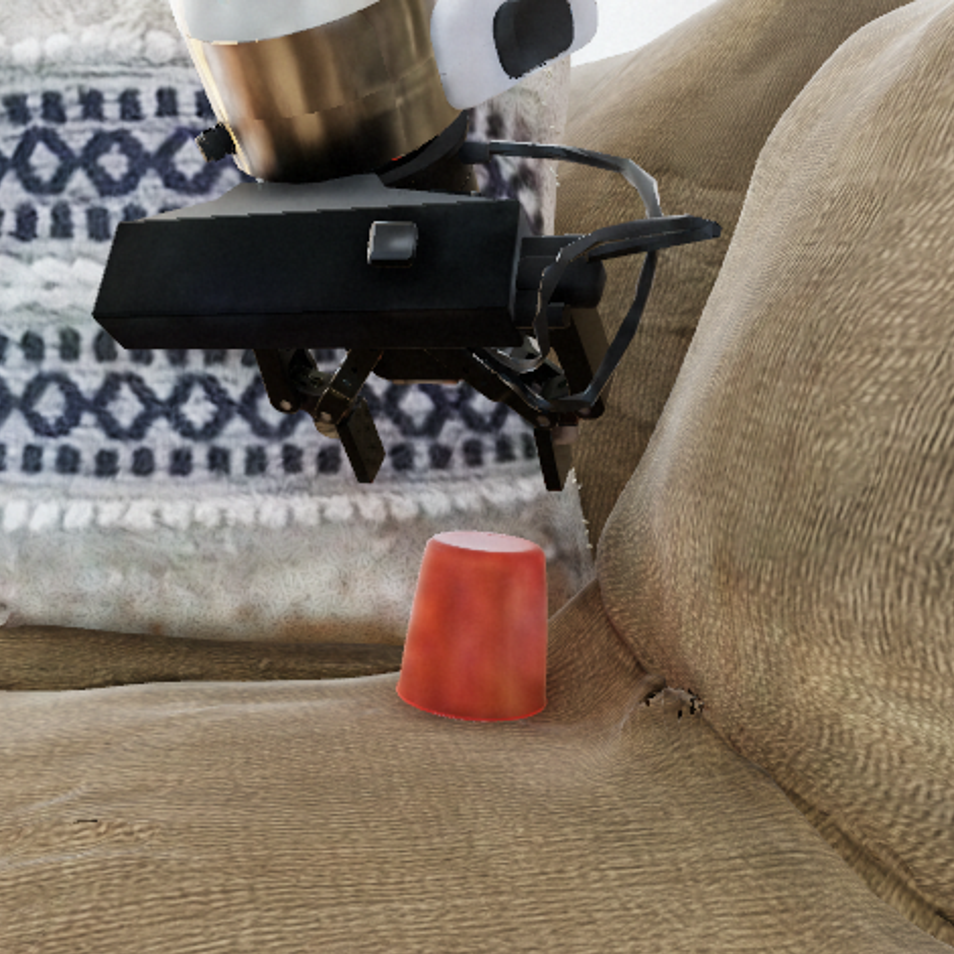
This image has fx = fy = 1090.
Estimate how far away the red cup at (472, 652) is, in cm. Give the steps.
True size ≈ 9.7 cm
Edge pixels: (470, 720), (476, 532)
Size in the image = sqrt((476 - 470)^2 + (720 - 532)^2) = 188 px
Distance = focal length * true size / size in the image = 1090 * 9.7 / 188 = 56.2 cm
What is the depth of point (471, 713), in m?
0.53
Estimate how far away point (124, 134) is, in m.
0.61
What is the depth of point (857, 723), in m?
0.44
